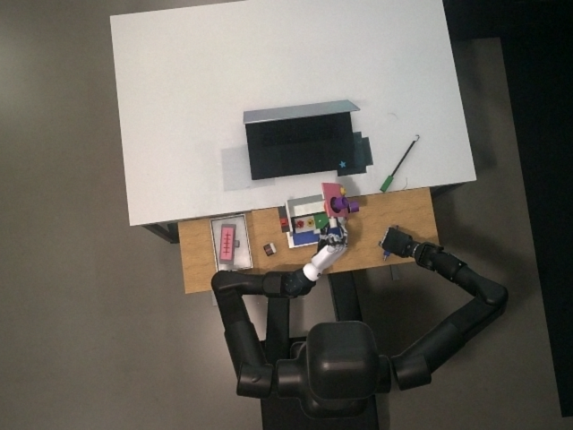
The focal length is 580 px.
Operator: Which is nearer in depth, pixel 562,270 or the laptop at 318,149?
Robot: The laptop at 318,149 is in front.
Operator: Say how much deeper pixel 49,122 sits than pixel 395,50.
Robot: Around 0.71 metres, I think.
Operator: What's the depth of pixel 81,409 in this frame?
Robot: Approximately 2.61 metres.
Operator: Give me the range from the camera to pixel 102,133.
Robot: 2.81 metres, roughly.
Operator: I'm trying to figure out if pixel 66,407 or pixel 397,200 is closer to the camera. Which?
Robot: I'd say pixel 397,200.
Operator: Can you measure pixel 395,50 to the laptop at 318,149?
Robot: approx 0.47 metres
